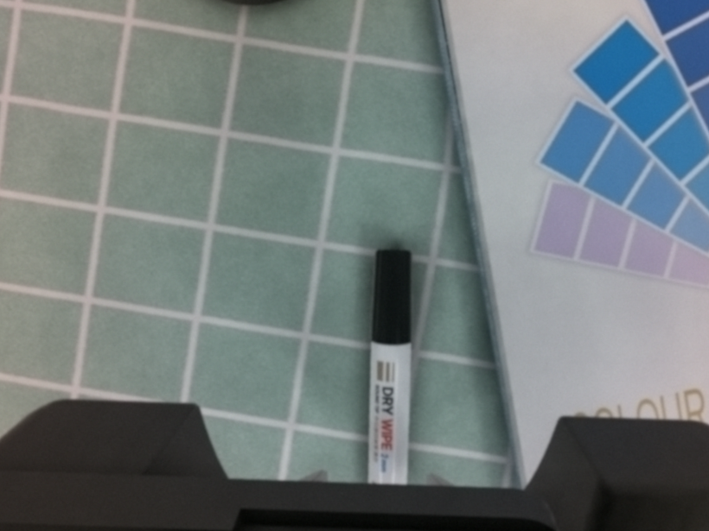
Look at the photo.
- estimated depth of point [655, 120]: 13.6 cm.
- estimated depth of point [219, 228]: 17.3 cm.
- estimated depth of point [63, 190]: 17.8 cm.
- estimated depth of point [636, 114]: 13.7 cm.
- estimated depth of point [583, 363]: 14.1 cm.
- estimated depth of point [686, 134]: 13.5 cm.
